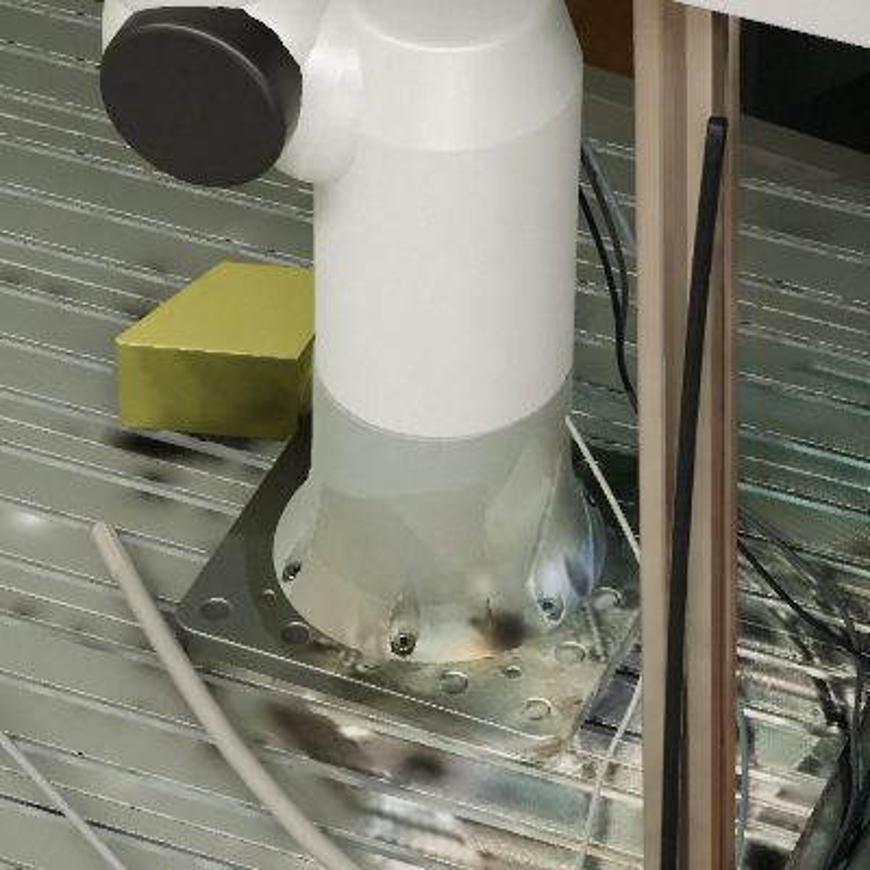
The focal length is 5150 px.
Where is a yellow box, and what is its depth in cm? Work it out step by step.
Location: (172, 377)
Opposite edges: (212, 434), (217, 263)
Apparent size = sqrt((217 - 212)^2 + (434 - 263)^2) = 171 px
Real size ≈ 9.4 cm
Depth = focal length * real size / apparent size = 5150 * 9.4 / 171 = 283.1 cm
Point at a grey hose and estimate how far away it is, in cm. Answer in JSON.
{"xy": [303, 827], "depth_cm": 252.5}
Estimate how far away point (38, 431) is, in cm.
279.0
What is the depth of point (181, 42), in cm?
241.5
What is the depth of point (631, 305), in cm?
285.2
